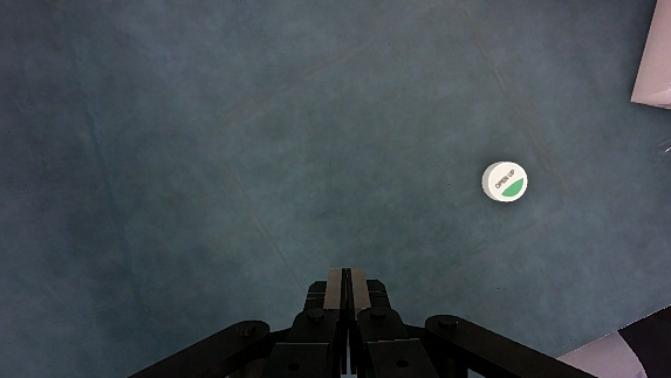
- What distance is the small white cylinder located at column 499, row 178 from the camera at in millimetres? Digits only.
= 297
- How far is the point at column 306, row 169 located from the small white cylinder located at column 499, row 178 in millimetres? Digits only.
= 150
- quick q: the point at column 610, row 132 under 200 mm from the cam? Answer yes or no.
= no
